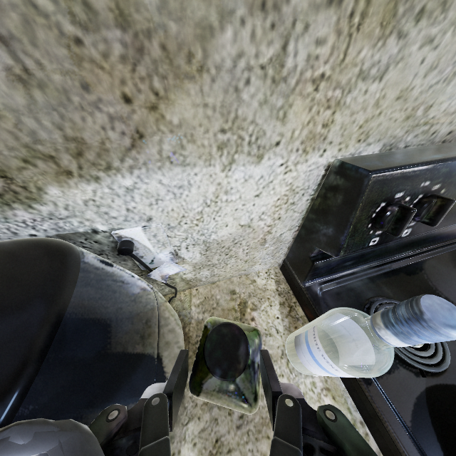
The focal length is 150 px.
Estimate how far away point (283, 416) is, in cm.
7.7
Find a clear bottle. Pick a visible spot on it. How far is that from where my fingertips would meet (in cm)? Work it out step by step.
Where the fingertips would meet: at (224, 357), depth ≈ 13.1 cm
Clear bottle: at (358, 354), depth ≈ 16.8 cm
Forward = object depth − fingertip depth = 16.8 − 13.1 = 3.7 cm
Right of the fingertips ≈ 14.6 cm
Down from the fingertips ≈ 2.7 cm
Distance = √(forward² + right² + down²) = √(3.7² + 14.6² + 2.7²) = 15.3 cm
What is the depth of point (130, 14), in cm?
10.7
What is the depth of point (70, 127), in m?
0.139
